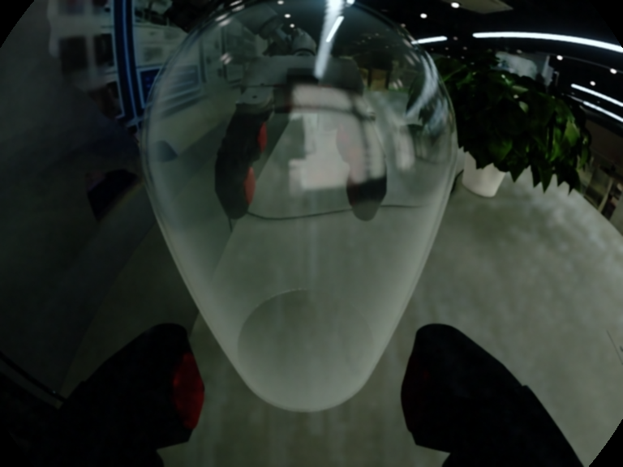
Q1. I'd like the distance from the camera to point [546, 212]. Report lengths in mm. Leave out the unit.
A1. 469

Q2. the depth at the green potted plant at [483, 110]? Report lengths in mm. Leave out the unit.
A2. 290

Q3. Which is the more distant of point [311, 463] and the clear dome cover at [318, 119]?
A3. point [311, 463]

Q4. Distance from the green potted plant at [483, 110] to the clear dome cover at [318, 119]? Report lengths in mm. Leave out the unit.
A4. 394

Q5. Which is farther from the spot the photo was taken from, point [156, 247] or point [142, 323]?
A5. point [156, 247]

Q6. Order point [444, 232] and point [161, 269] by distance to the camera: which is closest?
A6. point [444, 232]

